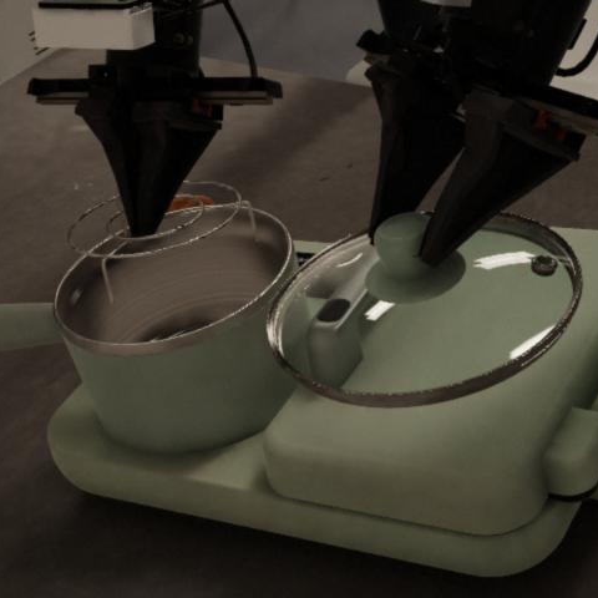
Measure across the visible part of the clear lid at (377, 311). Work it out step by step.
Physical size ≈ 15.6 cm
Endpoints: (268, 318), (580, 299)
Size in the image = √((580 − 268)² + (318 − 299)²) = 313 px
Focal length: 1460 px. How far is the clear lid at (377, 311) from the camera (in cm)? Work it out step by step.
Distance from the camera = focal length × physical size / size in the image = 1460 × 15.6 / 313 = 72.8 cm
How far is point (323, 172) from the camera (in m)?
1.29
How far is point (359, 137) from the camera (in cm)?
132.5
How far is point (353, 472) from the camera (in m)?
0.81
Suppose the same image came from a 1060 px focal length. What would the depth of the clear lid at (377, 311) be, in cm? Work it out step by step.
Distance from the camera = focal length × physical size / size in the image = 1060 × 15.6 / 313 = 52.8 cm
